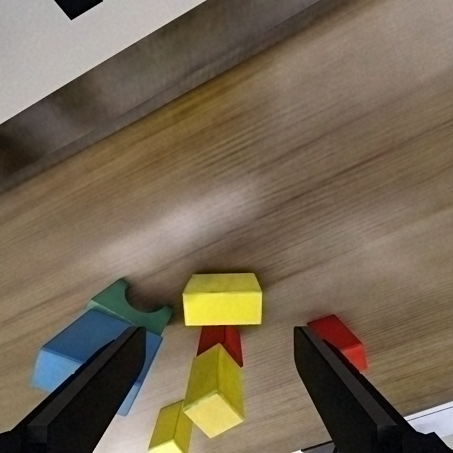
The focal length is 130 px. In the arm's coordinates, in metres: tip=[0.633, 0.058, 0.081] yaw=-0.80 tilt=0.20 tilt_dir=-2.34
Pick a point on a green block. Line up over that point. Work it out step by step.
Green block: pixel (110, 300)
Where the gripper would land: (221, 299)
Offset right in the image ≈ -0.090 m
Offset up in the image ≈ -0.006 m
Image right, in the arm's axes = (cos(yaw), sin(yaw)) = (cos(-0.80), sin(-0.80)) = (0.697, -0.717)
Image up, in the arm's axes = (-sin(yaw), cos(yaw)) = (0.717, 0.697)
Move = offset right · image right + offset up · image up = -0.090 · (0.697, -0.717) + (-0.006) · (0.717, 0.697) = (-0.067, 0.060) m
Goal = tip + move = (0.633, 0.058) + (-0.067, 0.060) = (0.566, 0.118) m
Distance to move = √((-0.067)² + 0.060²) = 0.090 m
Lined up to begin with (within 0.02 m)? 0.090 ≥ 0.02, so no
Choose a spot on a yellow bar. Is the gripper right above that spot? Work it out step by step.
Yellow bar: pixel (226, 306)
Where the gripper would land: (221, 299)
Offset right in the image ≈ 0.004 m
Offset up in the image ≈ -0.006 m
Image right, in the arm's axes = (cos(yaw), sin(yaw)) = (cos(-0.80), sin(-0.80)) = (0.697, -0.717)
Image up, in the arm's axes = (-sin(yaw), cos(yaw)) = (0.717, 0.697)
Move = offset right · image right + offset up · image up = 0.004 · (0.697, -0.717) + (-0.006) · (0.717, 0.697) = (-0.002, -0.007) m
Goal = tip + move = (0.633, 0.058) + (-0.002, -0.007) = (0.631, 0.051) m
Distance to move = √((-0.002)² + (-0.007)²) = 0.007 m
Lined up (within 0.02 m)? 0.007 < 0.02, so yes
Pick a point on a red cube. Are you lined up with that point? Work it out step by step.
Red cube: pixel (214, 336)
Where the gripper would land: (221, 299)
Offset right in the image ≈ -0.006 m
Offset up in the image ≈ -0.044 m
Image right, in the arm's axes = (cos(yaw), sin(yaw)) = (cos(-0.80), sin(-0.80)) = (0.697, -0.717)
Image up, in the arm's axes = (-sin(yaw), cos(yaw)) = (0.717, 0.697)
Move = offset right · image right + offset up · image up = -0.006 · (0.697, -0.717) + (-0.044) · (0.717, 0.697) = (-0.036, -0.026) m
Goal = tip + move = (0.633, 0.058) + (-0.036, -0.026) = (0.597, 0.032) m
Distance to move = √((-0.036)² + (-0.026)²) = 0.044 m
Lined up (within 0.02 m)? 0.044 ≥ 0.02, so no
